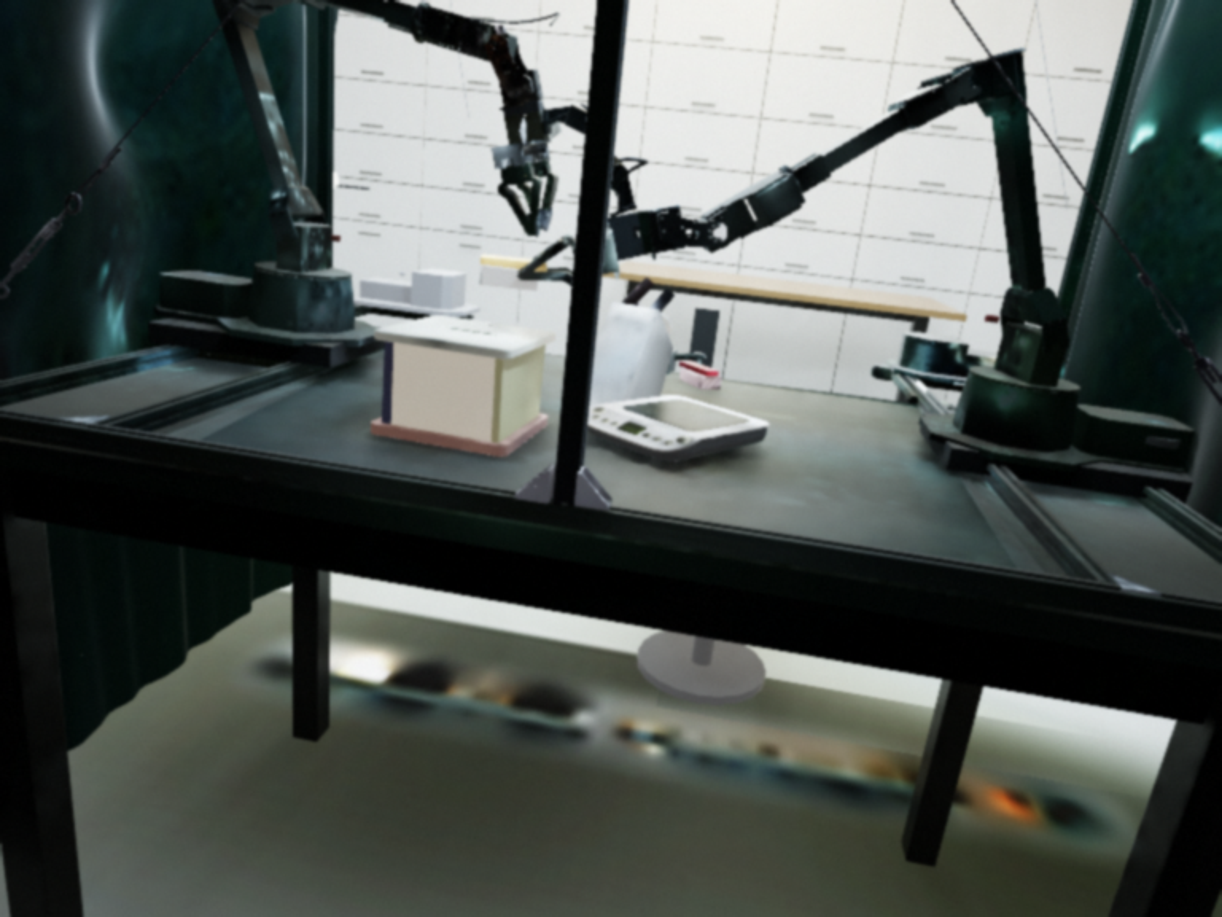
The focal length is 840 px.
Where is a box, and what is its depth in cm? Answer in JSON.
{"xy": [484, 413], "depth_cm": 85.6}
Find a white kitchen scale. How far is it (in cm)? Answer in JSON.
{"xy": [664, 429], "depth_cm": 91.3}
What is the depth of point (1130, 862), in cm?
75.4
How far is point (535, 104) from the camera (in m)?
1.032
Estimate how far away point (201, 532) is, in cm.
78.3
